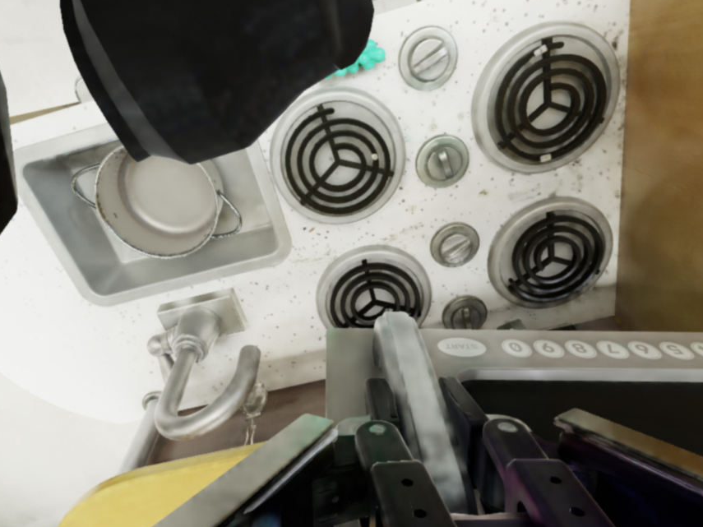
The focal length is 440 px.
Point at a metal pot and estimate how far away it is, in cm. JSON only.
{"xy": [165, 195], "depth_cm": 51.9}
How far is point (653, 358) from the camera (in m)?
0.219
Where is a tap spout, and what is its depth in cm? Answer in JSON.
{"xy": [171, 399], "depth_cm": 38.6}
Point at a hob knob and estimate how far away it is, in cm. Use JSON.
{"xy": [424, 64], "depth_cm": 38.2}
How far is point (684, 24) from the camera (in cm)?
33.0
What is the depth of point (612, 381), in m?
0.214
